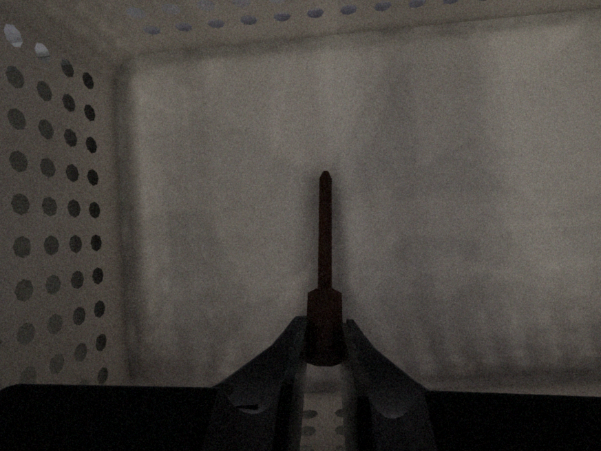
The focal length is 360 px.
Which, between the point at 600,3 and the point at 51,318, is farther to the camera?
the point at 51,318

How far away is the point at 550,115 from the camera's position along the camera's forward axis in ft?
0.592

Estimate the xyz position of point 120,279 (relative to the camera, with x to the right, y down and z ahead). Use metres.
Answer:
(-0.097, 0.029, 0.196)

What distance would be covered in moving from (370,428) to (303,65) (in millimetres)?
177

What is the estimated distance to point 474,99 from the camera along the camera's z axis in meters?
0.184

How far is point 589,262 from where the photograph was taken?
178 mm

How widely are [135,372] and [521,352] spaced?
0.206 meters

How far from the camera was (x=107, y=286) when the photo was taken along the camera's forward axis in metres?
0.185

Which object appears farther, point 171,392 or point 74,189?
point 74,189

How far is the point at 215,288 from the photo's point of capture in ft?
0.645

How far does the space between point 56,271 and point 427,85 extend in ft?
0.650

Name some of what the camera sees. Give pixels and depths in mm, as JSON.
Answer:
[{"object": "dark rod", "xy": [327, 338], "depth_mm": 130}]

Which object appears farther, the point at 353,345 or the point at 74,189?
the point at 74,189

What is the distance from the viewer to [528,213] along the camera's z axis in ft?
0.593

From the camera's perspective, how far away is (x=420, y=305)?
18.6cm

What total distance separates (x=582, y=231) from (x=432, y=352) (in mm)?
100

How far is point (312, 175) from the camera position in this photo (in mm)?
192

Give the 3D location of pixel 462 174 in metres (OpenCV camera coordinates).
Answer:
(0.086, -0.027, 0.184)
